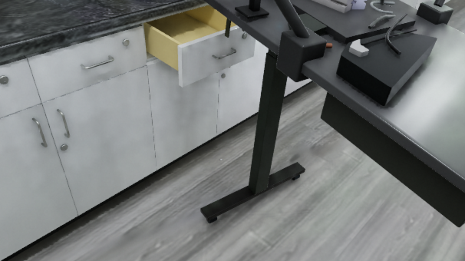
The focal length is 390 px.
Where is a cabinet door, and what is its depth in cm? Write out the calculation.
Pixel: (118, 143)
Endpoints: (59, 158), (152, 126)
Size in pixels = √((152 − 59)² + (158 − 126)²) = 98 px
Real size ≈ 39.7 cm
Depth = focal length × real size / size in pixels = 390 × 39.7 / 98 = 158.0 cm
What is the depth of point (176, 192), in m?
1.93
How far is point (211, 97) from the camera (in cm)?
189.9
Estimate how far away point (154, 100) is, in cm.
160.6
